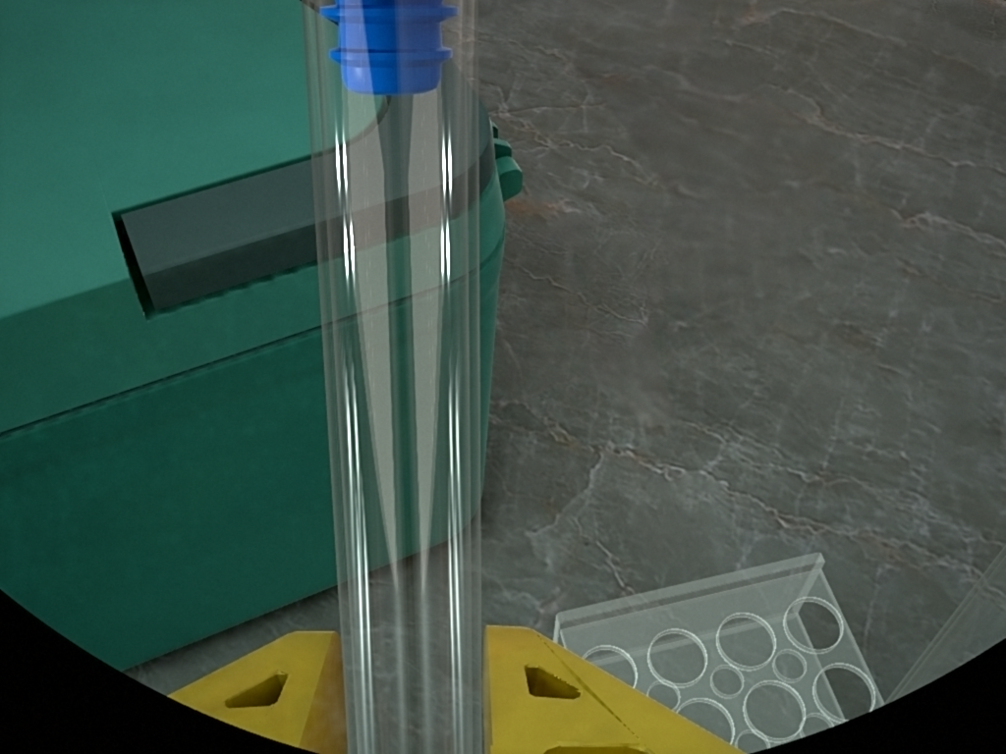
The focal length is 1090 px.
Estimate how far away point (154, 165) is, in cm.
21.4
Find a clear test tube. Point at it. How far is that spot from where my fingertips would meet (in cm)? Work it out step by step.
Where the fingertips would meet: at (416, 657), depth: about 11.9 cm
Clear test tube: at (364, 144), depth: about 8.8 cm
Ahead = object depth - fingertip depth = 8.8 - 11.9 = -3.1 cm
Right of the fingertips: about -0.2 cm
Down from the fingertips: about -4.9 cm
Distance = sqrt(ahead^2 + right^2 + down^2) = sqrt((-3.1)^2 + (-0.2)^2 + (-4.9)^2) = 5.8 cm
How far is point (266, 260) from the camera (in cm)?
20.7
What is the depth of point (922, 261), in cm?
40.8
